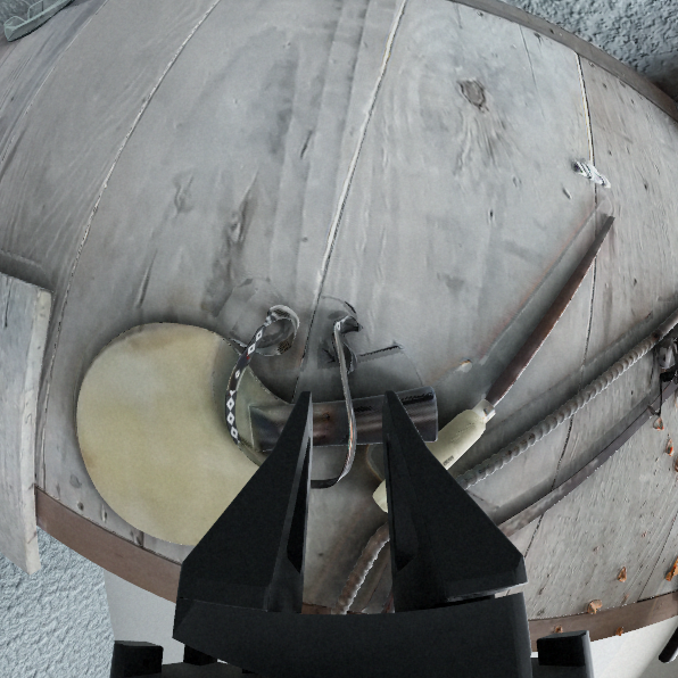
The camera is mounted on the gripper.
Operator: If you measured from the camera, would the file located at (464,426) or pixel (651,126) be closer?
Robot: I'd say the file located at (464,426).
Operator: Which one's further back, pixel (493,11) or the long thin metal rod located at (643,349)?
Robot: I think pixel (493,11).
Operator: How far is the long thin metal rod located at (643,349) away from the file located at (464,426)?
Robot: 0.175 m or so.
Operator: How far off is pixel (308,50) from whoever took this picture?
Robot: Roughly 0.237 m.
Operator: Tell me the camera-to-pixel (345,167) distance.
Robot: Estimated at 0.229 m.
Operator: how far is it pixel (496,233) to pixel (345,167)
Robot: About 0.117 m, straight-line.
